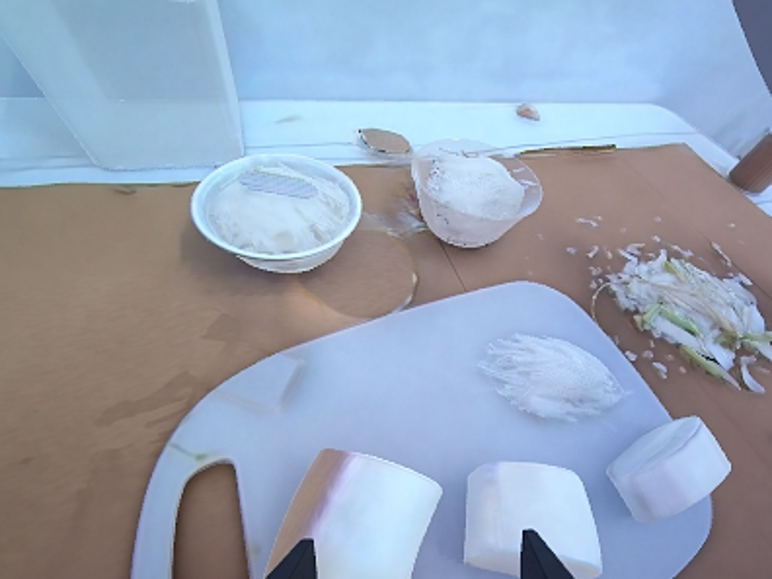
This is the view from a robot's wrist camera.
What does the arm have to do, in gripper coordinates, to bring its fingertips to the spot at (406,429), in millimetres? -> 12 millimetres to the left / 50 millimetres down / 119 millimetres forward
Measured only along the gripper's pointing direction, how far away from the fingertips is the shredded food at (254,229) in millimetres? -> 167 millimetres
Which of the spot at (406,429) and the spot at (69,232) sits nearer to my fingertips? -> the spot at (406,429)
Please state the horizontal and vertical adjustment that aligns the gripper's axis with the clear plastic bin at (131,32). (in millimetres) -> 203 millimetres to the left / 199 millimetres up
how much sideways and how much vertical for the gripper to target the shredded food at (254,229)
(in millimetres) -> 115 millimetres to the left / 69 millimetres up
